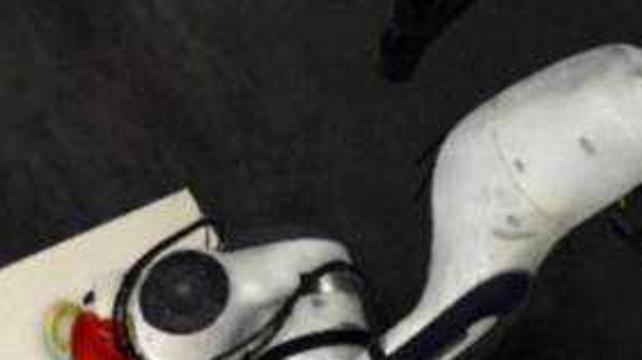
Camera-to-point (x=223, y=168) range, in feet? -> 9.1 ft
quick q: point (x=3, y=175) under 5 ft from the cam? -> No
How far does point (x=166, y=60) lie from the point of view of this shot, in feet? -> 9.4 ft
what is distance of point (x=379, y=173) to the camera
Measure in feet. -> 9.2 ft
